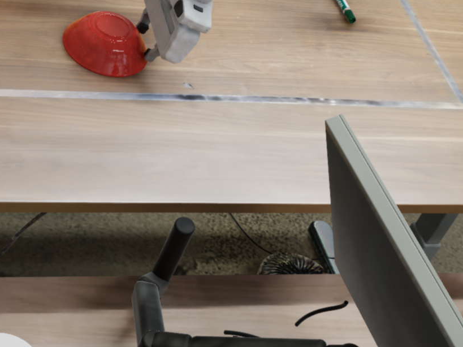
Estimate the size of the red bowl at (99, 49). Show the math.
True size ≈ 13.4 cm
Edges: (75, 62), (138, 30)
Size in pixels = √((138 - 75)² + (62 - 30)²) = 71 px
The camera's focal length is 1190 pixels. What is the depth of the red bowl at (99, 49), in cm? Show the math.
Distance = focal length × true size / size in pixels = 1190 × 13.4 / 71 = 224.6 cm
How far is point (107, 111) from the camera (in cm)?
209.8
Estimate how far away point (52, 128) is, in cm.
202.4
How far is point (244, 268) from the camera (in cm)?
320.0
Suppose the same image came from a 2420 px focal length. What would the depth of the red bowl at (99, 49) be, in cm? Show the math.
Distance = focal length × true size / size in pixels = 2420 × 13.4 / 71 = 456.7 cm
